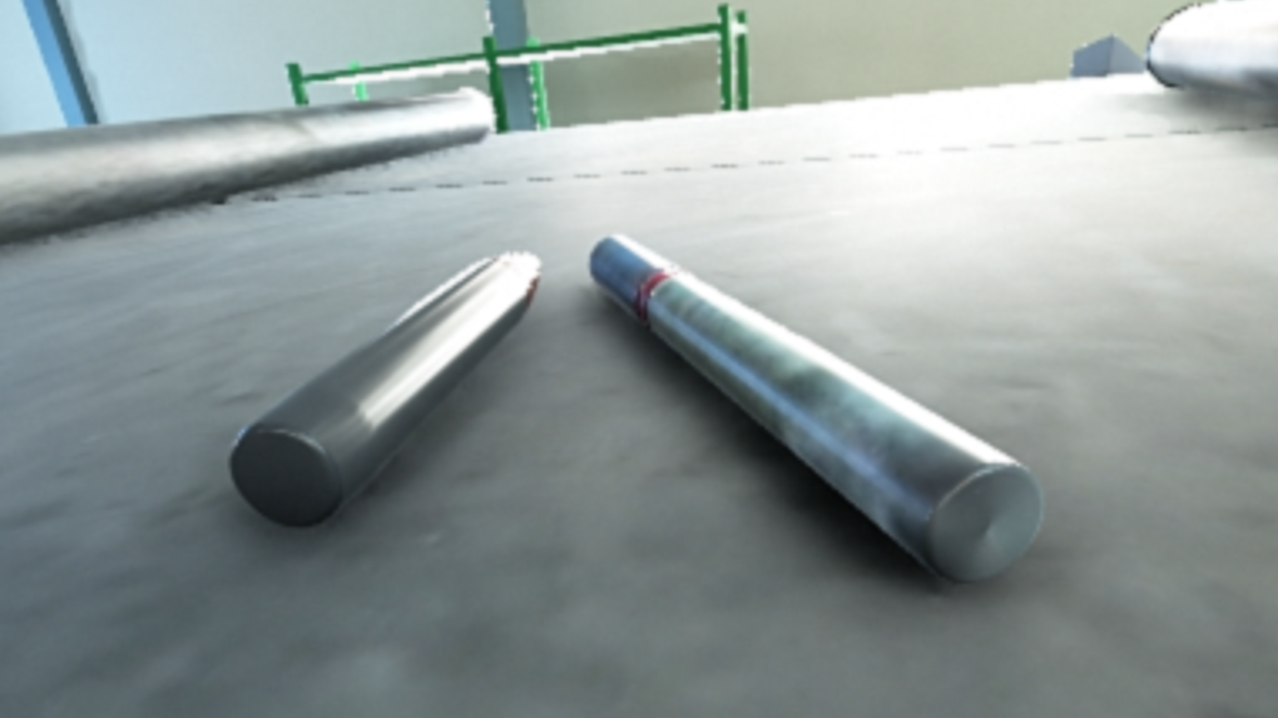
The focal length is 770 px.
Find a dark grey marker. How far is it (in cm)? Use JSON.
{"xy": [337, 444], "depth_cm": 9.4}
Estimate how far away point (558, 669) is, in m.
0.070
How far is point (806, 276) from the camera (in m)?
0.189
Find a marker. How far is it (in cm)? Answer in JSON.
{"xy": [897, 444], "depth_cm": 7.8}
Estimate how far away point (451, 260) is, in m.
0.255
